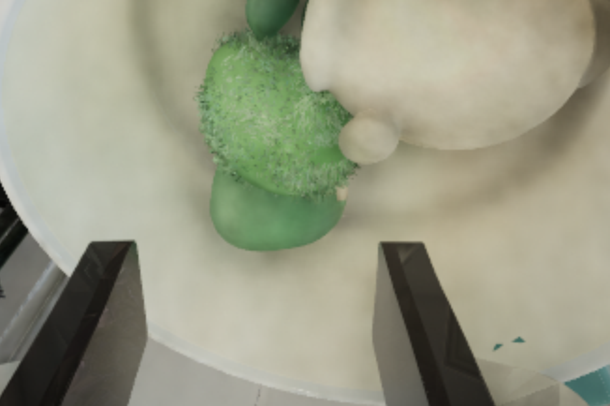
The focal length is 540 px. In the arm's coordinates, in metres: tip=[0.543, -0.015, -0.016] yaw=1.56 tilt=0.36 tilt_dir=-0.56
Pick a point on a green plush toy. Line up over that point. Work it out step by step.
Green plush toy: pixel (249, 128)
Spot straight below the gripper: (294, 150)
Gap right in the picture ≈ -0.010 m
Gap up in the picture ≈ 0.003 m
Picture right, in the arm's axes = (cos(yaw), sin(yaw)) = (cos(1.56), sin(1.56)) = (0.011, 1.000)
Picture up, in the arm's axes = (-sin(yaw), cos(yaw)) = (-1.000, 0.011)
Move = gap right × picture right + gap up × picture up = -0.010 × (0.011, 1.000) + 0.003 × (-1.000, 0.011) = (-0.003, -0.010) m
Goal = tip + move = (0.543, -0.015) + (-0.003, -0.010) = (0.540, -0.025) m
Distance to move = √((-0.003)² + (-0.010)²) = 0.010 m
Lined up to begin with (within 0.02 m)? 0.010 < 0.02, so yes
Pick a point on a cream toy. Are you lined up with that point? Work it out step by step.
Cream toy: pixel (408, 4)
Spot straight below the gripper: (294, 150)
Gap right in the picture ≈ 0.021 m
Gap up in the picture ≈ 0.036 m
Picture right, in the arm's axes = (cos(yaw), sin(yaw)) = (cos(1.56), sin(1.56)) = (0.011, 1.000)
Picture up, in the arm's axes = (-sin(yaw), cos(yaw)) = (-1.000, 0.011)
Move = gap right × picture right + gap up × picture up = 0.021 × (0.011, 1.000) + 0.036 × (-1.000, 0.011) = (-0.036, 0.021) m
Goal = tip + move = (0.543, -0.015) + (-0.036, 0.021) = (0.507, 0.006) m
Distance to move = √((-0.036)² + 0.021²) = 0.042 m
Lined up (within 0.02 m)? 0.042 ≥ 0.02, so no
